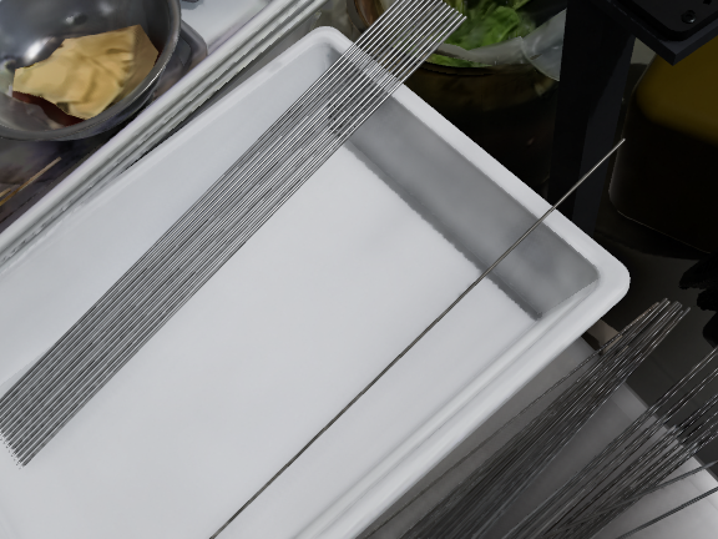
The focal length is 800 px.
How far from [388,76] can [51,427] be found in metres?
0.306

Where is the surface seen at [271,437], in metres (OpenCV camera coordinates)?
(-0.053, 0.101, 0.479)

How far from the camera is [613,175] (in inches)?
42.09

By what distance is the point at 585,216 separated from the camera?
92.7 cm

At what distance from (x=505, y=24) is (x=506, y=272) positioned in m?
0.618

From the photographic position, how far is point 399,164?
0.533m

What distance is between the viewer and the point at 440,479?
45.4cm

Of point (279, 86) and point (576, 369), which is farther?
point (279, 86)

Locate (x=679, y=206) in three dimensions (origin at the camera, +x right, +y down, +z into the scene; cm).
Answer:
(40.3, -7.9, 100.9)

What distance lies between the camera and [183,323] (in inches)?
20.57

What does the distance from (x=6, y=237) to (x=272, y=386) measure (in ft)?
0.610

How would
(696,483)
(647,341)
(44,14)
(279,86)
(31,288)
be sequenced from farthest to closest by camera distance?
(44,14) → (279,86) → (31,288) → (647,341) → (696,483)

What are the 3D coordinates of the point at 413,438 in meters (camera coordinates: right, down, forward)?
(0.030, 0.094, 0.443)

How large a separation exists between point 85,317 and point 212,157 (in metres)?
0.134

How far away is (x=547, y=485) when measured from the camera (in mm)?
446

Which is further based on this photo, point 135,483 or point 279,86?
point 279,86

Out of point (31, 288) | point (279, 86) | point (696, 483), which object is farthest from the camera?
point (279, 86)

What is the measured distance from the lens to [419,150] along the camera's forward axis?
0.510 meters

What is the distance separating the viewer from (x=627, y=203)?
107.2cm

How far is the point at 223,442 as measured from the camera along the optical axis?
482 millimetres

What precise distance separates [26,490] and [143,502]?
0.255 feet

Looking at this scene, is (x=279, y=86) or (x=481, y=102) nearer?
(x=279, y=86)

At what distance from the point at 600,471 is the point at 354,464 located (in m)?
0.137
